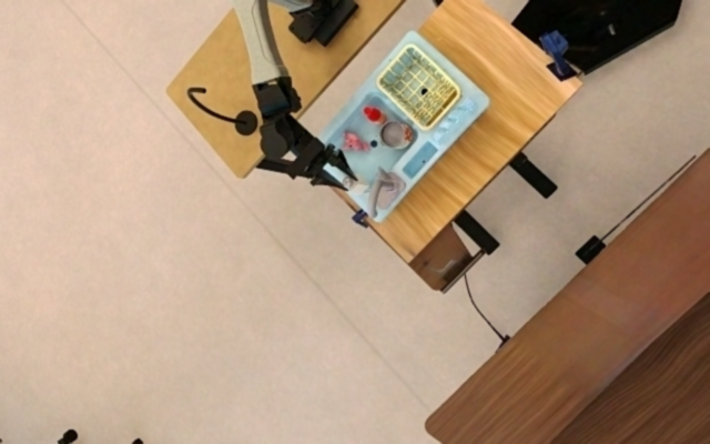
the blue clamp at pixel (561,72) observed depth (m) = 1.4
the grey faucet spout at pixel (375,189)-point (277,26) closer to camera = grey faucet spout at pixel (375,189)
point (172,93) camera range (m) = 1.8
